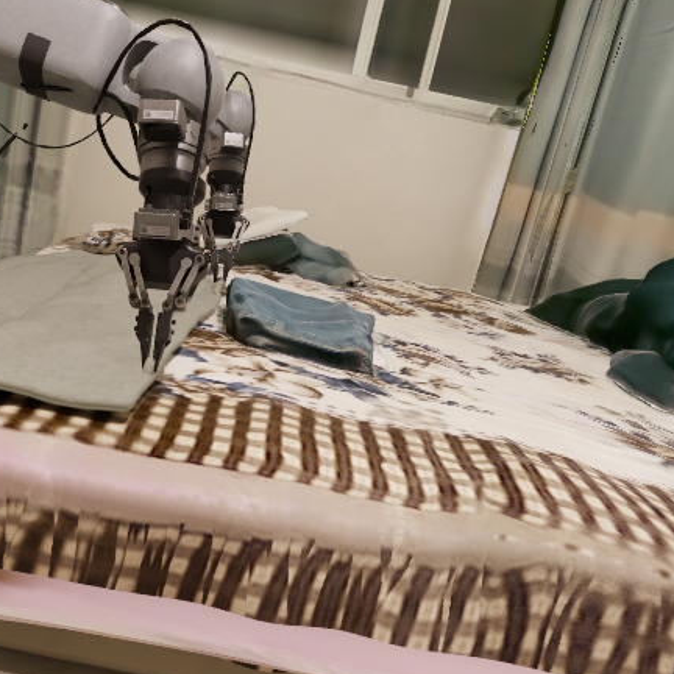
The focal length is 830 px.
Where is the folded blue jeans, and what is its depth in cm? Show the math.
Pixel: (270, 308)
Opposite edges: (226, 307), (374, 344)
Apparent size = √((374 - 226)² + (344 - 307)²) = 153 px
True size ≈ 22.0 cm
Depth = focal length · true size / apparent size = 830 · 22.0 / 153 = 119.3 cm
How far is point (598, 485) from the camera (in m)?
0.776
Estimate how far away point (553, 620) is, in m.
0.681
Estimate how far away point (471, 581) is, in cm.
67.0
